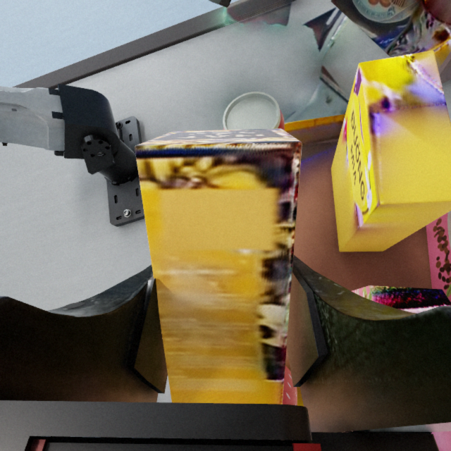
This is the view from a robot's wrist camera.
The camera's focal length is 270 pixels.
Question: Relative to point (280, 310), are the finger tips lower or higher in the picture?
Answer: higher

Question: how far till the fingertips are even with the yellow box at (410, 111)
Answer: 89 millimetres

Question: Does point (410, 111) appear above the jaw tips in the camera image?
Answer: yes

